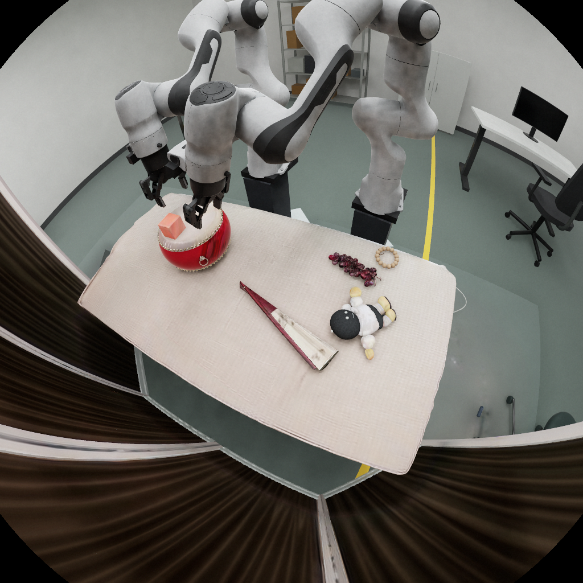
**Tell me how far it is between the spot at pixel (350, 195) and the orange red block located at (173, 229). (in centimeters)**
162.5 cm.

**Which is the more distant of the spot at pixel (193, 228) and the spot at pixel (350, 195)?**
The spot at pixel (350, 195).

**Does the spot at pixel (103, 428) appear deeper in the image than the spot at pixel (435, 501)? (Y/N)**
Y.

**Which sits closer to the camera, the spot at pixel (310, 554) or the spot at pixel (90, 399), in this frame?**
The spot at pixel (310, 554).

